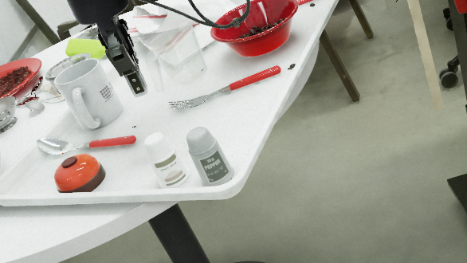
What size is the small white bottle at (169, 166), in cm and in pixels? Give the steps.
Actual span: about 7.6 cm
Edge pixels: (152, 133), (179, 186)
Apparent span = sqrt((179 - 152)^2 + (186 - 133)^2) = 59 px
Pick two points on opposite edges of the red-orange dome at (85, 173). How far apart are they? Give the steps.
Actual span: about 6.9 cm
Edge pixels: (55, 173), (105, 173)
Apparent span = 105 - 55 = 50 px
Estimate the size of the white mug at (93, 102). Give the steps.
Actual span: about 12.6 cm
Edge pixels: (72, 64), (106, 125)
Apparent span = sqrt((106 - 72)^2 + (125 - 64)^2) = 70 px
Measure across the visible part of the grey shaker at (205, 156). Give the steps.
Actual span: about 3.9 cm
Edge pixels: (193, 162), (222, 150)
Apparent span = sqrt((222 - 193)^2 + (162 - 150)^2) = 31 px
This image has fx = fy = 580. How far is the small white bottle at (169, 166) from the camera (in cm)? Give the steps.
Depth = focal length * actual span / apparent span = 580 * 7.6 / 59 = 74.7 cm
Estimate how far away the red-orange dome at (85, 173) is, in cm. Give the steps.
Depth = focal length * actual span / apparent span = 580 * 6.9 / 50 = 80.0 cm
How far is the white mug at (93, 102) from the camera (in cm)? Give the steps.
Depth = focal length * actual span / apparent span = 580 * 12.6 / 70 = 104.4 cm
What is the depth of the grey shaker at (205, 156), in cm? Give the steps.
Depth = focal length * actual span / apparent span = 580 * 3.9 / 31 = 73.0 cm
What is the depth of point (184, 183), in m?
0.76
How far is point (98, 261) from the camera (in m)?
1.90
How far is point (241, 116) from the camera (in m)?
0.85
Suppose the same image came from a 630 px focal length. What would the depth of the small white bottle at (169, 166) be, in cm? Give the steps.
Depth = focal length * actual span / apparent span = 630 * 7.6 / 59 = 81.2 cm
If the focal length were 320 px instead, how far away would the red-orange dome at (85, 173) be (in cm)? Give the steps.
Depth = focal length * actual span / apparent span = 320 * 6.9 / 50 = 44.2 cm
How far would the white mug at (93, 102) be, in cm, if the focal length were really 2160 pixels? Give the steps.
Depth = focal length * actual span / apparent span = 2160 * 12.6 / 70 = 388.8 cm
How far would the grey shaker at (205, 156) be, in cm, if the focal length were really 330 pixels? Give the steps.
Depth = focal length * actual span / apparent span = 330 * 3.9 / 31 = 41.5 cm
